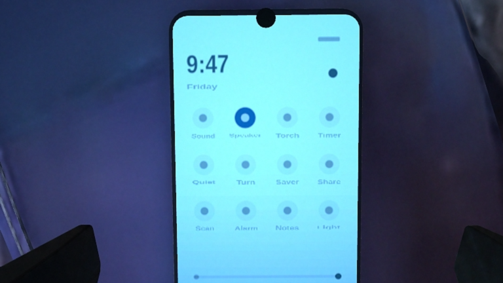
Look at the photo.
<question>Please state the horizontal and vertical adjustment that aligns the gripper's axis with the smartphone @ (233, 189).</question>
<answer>1.3 cm to the left and 1.8 cm down.</answer>
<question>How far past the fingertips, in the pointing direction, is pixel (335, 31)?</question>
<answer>7.4 cm.</answer>
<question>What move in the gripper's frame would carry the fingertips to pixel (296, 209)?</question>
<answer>1.0 cm to the right, 2.5 cm down and 4.8 cm forward.</answer>
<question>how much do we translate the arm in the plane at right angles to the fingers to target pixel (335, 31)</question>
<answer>2.4 cm to the right and 3.6 cm up.</answer>
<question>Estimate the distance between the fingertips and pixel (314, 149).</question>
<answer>5.9 cm.</answer>
